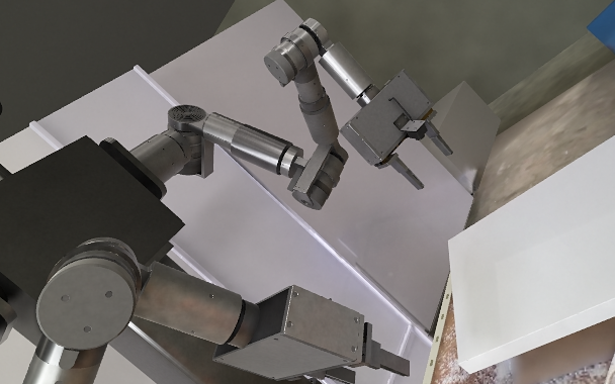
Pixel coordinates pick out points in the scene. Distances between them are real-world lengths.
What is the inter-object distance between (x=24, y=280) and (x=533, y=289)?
668mm

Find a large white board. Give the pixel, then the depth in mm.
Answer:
(510, 286), 401 mm

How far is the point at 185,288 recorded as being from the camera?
35.4 centimetres

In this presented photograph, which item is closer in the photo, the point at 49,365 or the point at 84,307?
the point at 84,307

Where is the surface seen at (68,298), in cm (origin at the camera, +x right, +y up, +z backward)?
(-15.0, -6.6, -25.6)

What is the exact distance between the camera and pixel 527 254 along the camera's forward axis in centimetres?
41.2

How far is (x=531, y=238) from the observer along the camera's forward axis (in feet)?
1.386

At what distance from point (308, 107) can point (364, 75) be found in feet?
0.435

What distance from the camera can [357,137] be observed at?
0.651 meters

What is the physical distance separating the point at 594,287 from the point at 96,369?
0.394m

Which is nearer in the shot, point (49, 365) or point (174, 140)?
point (49, 365)

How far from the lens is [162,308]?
1.125 ft

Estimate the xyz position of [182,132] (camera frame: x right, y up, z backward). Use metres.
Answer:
(-0.306, 0.147, -0.985)

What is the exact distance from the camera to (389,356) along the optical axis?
0.415 meters

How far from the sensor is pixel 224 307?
36.6 centimetres

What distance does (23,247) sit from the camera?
2.037ft

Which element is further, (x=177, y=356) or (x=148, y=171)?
(x=148, y=171)

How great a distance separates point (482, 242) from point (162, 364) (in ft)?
1.860
